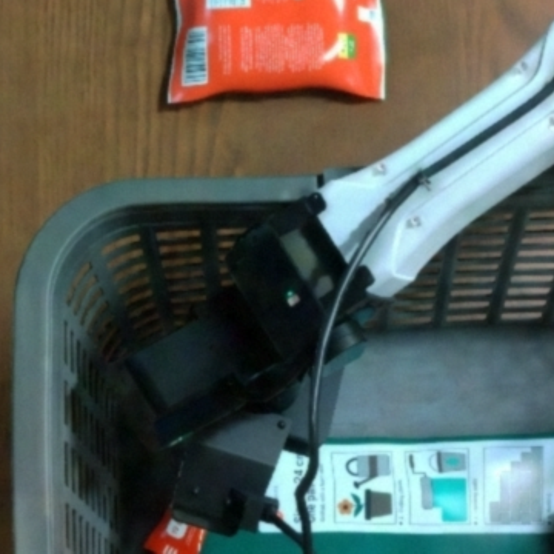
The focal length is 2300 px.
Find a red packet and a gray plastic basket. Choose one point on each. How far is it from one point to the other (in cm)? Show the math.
Red packet: at (280, 6), depth: about 160.9 cm
Gray plastic basket: at (411, 390), depth: about 151.7 cm
Gap across the image: about 26.9 cm
Depth gap = 160.9 - 151.7 = 9.2 cm
Total distance = sqrt(gap across the image^2 + depth gap^2) = sqrt(26.9^2 + 9.2^2) = 28.4 cm
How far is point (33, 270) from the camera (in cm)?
129.5
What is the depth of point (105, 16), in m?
1.644
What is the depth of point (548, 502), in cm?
147.8
